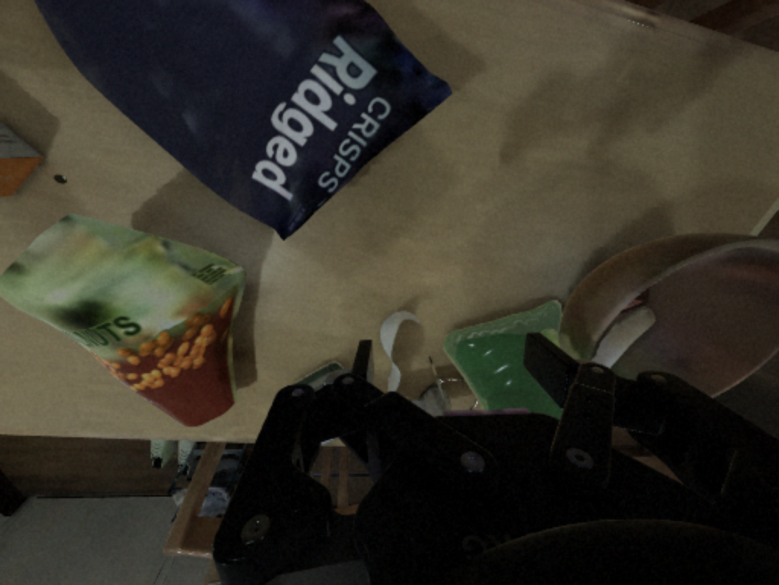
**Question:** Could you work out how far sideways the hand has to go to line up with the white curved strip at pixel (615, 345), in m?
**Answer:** 0.340 to the right

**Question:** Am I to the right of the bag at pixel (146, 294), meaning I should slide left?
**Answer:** Yes.

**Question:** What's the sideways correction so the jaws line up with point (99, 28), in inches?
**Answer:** 10.3 to the left

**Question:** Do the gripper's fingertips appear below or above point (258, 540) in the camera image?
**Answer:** Above.

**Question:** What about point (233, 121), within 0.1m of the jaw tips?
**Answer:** No.

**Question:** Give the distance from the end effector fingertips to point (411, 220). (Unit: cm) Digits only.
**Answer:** 23.9

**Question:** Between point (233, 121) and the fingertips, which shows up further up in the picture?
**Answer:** Point (233, 121).

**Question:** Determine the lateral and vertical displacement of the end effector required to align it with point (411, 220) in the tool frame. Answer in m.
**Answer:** 0.005 to the left, 0.068 up

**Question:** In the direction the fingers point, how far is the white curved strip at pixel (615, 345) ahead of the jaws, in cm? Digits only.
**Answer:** 26.2

